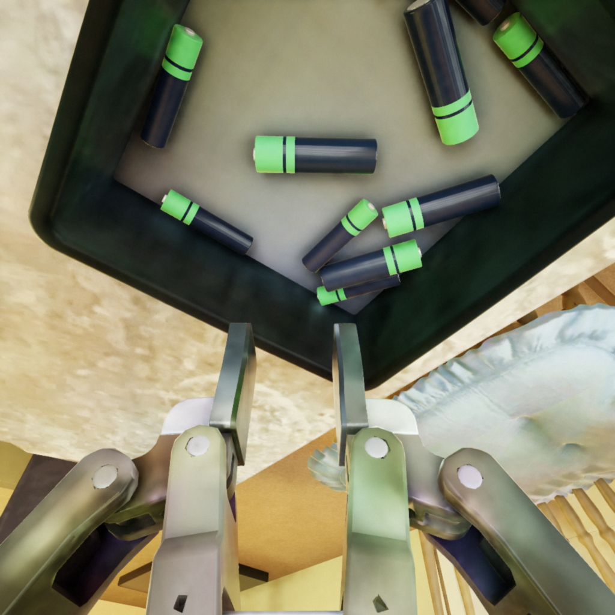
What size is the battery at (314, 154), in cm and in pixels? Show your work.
True size ≈ 4.9 cm
Edges: (253, 154), (377, 156)
Size in the image = √((377 − 253)² + (156 − 154)²) = 124 px
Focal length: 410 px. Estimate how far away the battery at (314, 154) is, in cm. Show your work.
Depth = focal length × true size / size in the image = 410 × 4.9 / 124 = 16.2 cm
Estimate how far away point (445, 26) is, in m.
0.135
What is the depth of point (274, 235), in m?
0.202
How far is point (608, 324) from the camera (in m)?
0.413
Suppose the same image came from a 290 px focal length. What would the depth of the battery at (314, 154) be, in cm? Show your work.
Depth = focal length × true size / size in the image = 290 × 4.9 / 124 = 11.5 cm
